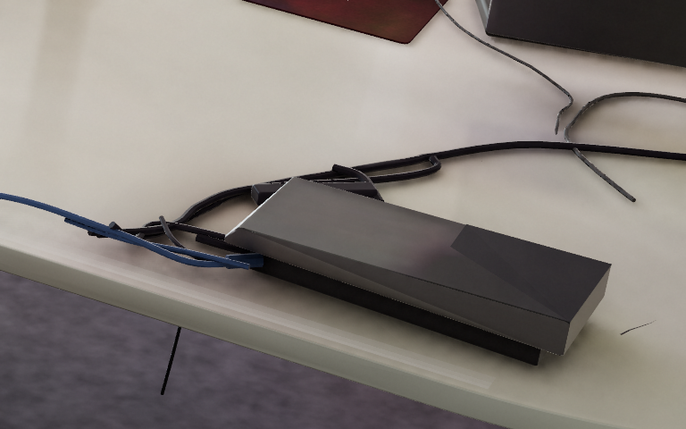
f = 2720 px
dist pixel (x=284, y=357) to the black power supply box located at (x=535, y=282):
0.19 m
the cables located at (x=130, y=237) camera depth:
2.02 m
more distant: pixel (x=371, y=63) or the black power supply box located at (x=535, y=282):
pixel (x=371, y=63)
